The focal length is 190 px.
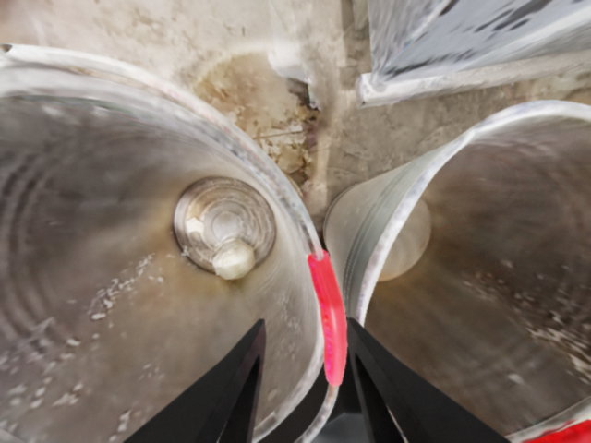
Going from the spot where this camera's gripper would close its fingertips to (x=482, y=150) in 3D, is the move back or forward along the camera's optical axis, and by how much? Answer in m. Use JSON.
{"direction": "forward", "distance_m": 0.115}

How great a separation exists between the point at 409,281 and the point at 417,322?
10.0 cm

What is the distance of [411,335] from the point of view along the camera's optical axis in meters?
0.320

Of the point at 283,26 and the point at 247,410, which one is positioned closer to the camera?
the point at 247,410

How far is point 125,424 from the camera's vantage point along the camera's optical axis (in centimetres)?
19.9

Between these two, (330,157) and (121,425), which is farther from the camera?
(330,157)

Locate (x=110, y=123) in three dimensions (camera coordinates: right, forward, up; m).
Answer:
(-0.156, 0.156, 0.083)

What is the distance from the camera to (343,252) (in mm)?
245

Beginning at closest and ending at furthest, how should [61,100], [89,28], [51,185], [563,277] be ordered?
[61,100] < [51,185] < [563,277] < [89,28]

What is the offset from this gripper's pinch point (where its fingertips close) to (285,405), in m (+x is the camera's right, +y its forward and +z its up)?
(-0.014, 0.069, -0.110)

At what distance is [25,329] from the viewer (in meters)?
0.194

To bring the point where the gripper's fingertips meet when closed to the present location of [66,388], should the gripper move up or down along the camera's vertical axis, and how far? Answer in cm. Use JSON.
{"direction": "down", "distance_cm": 12.2}

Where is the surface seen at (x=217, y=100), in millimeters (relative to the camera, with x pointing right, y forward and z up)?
(-161, 382, 251)

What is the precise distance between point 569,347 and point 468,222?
19.1 centimetres

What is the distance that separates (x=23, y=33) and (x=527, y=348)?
955 millimetres

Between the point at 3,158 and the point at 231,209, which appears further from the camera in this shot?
the point at 231,209

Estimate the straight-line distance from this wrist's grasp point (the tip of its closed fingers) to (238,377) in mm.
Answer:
46

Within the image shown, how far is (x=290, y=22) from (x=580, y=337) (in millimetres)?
639

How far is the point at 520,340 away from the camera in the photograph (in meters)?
0.263

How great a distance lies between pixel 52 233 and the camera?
21.4 centimetres

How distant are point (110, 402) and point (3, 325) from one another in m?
0.131

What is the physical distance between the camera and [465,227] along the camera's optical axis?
0.349m

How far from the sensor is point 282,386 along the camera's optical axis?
184mm

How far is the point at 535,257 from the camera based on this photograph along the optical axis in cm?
26.8

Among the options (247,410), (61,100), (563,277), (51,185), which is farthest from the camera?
(563,277)

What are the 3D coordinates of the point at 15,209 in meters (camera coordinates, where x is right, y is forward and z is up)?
(-0.270, 0.178, 0.012)

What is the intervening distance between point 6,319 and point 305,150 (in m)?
0.459
